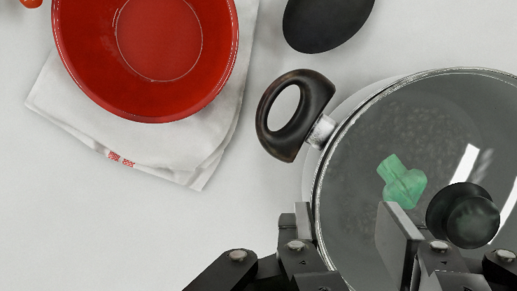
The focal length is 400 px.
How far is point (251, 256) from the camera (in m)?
0.121
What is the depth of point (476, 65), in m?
0.439
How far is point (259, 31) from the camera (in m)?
0.415
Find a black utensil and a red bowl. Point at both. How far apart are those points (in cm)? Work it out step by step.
Black utensil: pixel (315, 5), depth ≈ 40.2 cm
Red bowl: pixel (171, 60), depth ≈ 40.6 cm
Difference in the image plane ≈ 15.7 cm
Depth difference = 40.6 - 40.2 = 0.4 cm
Total distance = sqrt(difference in the image plane^2 + depth difference^2) = sqrt(15.7^2 + 0.4^2) = 15.7 cm
